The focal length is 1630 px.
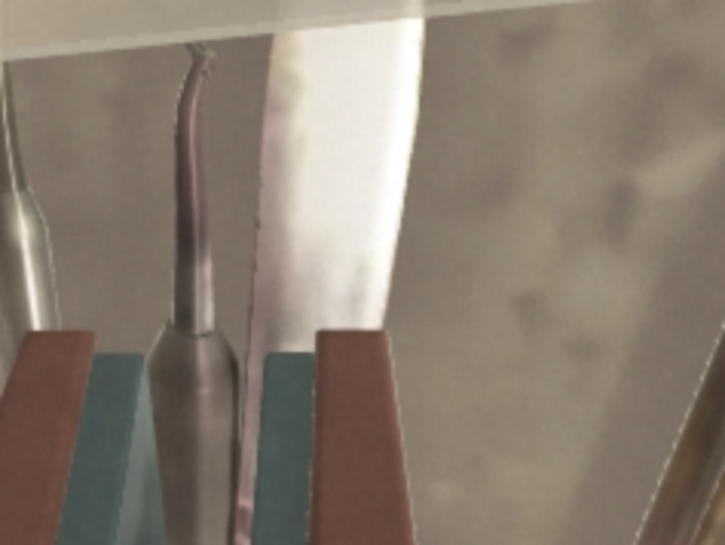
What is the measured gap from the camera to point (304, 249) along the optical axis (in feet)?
0.39

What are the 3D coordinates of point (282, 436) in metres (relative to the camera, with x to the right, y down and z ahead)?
(-0.004, 0.009, 0.091)

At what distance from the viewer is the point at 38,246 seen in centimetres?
12.5

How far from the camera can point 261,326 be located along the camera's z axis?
4.83 inches

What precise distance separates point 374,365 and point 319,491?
1.0 centimetres

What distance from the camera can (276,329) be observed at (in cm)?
12.2

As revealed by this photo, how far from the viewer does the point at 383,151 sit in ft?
0.38

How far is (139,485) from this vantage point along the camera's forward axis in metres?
0.09

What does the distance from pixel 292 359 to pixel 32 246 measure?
3.6 centimetres

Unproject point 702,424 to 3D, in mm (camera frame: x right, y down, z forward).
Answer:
(27, 12, 128)

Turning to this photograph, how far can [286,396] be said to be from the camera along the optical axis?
0.09 metres

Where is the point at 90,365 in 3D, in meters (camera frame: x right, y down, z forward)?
(-0.016, 0.005, 0.095)

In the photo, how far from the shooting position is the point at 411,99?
0.378 feet

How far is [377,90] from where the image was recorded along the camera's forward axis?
0.12 meters

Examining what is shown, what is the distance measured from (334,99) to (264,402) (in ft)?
0.10
